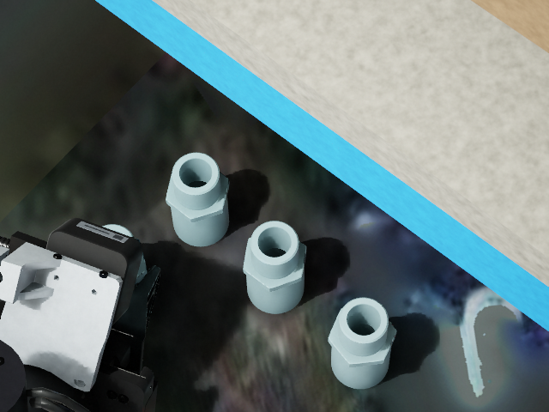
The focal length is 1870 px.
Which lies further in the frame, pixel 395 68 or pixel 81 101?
pixel 81 101

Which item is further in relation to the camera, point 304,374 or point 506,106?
point 304,374

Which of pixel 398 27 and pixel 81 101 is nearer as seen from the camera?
pixel 398 27

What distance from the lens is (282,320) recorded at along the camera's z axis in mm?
1015

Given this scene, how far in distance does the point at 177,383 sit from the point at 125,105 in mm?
172

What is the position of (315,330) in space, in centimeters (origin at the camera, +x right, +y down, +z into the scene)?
(2.2, 6.7, 101.3)

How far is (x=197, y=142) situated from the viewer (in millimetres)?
1062

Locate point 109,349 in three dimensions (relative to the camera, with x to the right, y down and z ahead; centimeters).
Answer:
(-8.2, 7.1, 92.8)

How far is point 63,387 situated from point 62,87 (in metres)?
0.23

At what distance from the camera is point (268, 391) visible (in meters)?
1.00

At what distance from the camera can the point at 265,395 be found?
99.7cm

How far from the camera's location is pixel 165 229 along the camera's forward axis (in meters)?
1.04

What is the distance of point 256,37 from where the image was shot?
484mm

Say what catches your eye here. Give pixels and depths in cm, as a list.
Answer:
- pipe adapter [353,342]: 94.6 cm
- pipe fitting [192,206]: 99.4 cm

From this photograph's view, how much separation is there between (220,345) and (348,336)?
3.66 inches

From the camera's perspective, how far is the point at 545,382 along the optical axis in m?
1.00

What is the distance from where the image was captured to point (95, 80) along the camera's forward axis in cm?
108.0

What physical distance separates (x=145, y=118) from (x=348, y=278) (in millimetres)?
152
